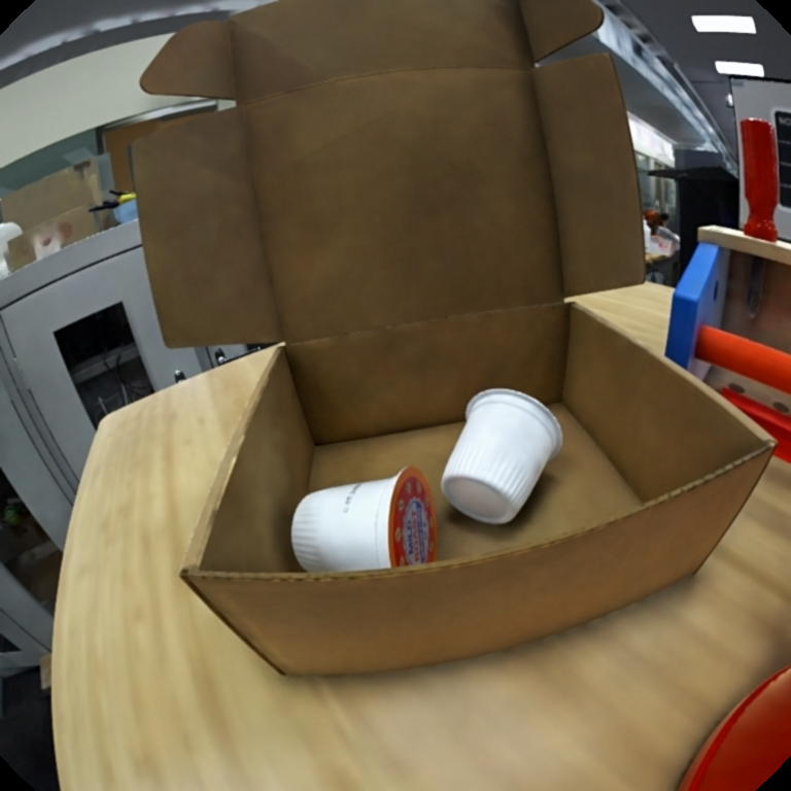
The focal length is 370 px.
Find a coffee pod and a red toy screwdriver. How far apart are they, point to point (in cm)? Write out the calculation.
Coffee pod: pixel (487, 460), depth ≈ 13.9 cm
Red toy screwdriver: pixel (762, 216), depth ≈ 12.5 cm
Gap across the image ≈ 23.3 cm
Depth gap = 13.9 − 12.5 = 1.4 cm
Distance = √(gap across the image² + depth gap²) = √(23.3² + 1.4²) = 23.3 cm
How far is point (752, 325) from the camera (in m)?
0.183
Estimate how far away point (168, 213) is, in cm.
13.7
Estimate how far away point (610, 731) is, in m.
0.067
